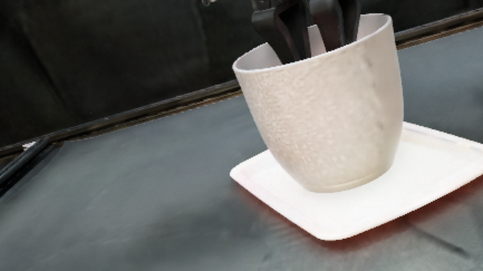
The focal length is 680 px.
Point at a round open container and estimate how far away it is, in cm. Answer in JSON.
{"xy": [356, 104], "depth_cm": 47.6}
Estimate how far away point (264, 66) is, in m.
0.565
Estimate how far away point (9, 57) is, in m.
0.986
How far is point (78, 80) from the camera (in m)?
0.993
